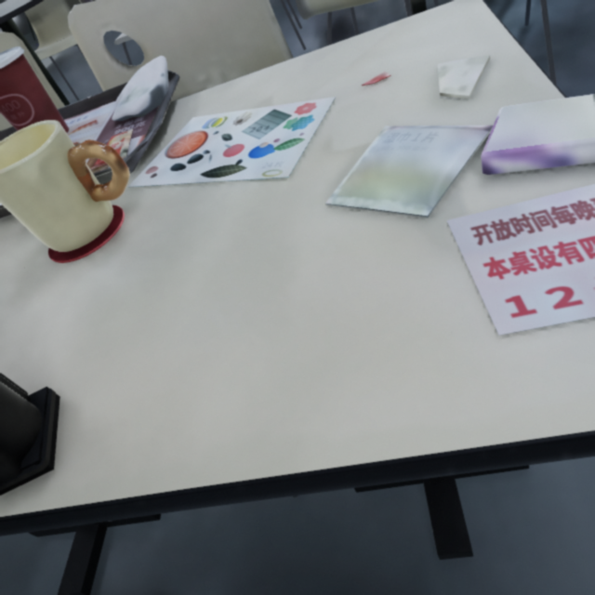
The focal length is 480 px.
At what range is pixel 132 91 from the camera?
0.686 metres

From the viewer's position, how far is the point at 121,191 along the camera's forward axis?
18.30 inches

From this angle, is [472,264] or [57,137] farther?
[57,137]

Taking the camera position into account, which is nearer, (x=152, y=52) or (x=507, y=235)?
(x=507, y=235)

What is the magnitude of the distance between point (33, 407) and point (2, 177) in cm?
21.9

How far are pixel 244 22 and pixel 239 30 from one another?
0.054 feet

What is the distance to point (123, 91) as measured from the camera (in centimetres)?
70.6

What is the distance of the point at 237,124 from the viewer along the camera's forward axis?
569mm

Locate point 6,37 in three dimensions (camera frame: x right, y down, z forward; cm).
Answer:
(-55.2, -49.2, 90.0)

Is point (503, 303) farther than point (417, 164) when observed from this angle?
No

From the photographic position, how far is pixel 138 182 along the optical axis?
550 millimetres

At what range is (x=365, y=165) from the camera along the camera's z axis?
411 mm

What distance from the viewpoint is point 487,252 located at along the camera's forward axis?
12.11 inches

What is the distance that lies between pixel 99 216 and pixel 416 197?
0.316 m

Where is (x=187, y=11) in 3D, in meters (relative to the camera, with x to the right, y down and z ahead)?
(-0.200, -0.518, 0.862)

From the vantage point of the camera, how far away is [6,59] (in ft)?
2.132

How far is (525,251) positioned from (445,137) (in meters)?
0.148
